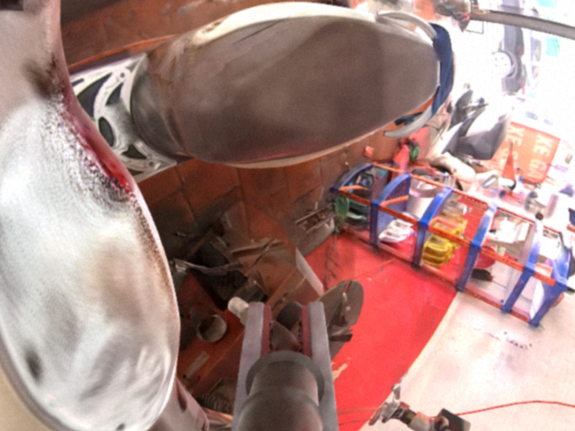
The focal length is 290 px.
which nearer the open metal pot at pixel (210, 329) vs the yellow oil bottle at pixel (442, 247): The open metal pot.
the blue cloth at pixel (441, 48) distance from lens: 69.4 centimeters.
point-to-point distance the open metal pot at pixel (210, 329)–the yellow oil bottle at pixel (442, 247): 149.1 centimeters.
the blue cloth at pixel (441, 48) ↔ the point at (130, 160) distance: 102.9 centimeters.
more remote of the point at (569, 260) and the point at (457, 231): The point at (457, 231).
real distance the point at (338, 141) to the point at (569, 260): 153.4 centimeters.
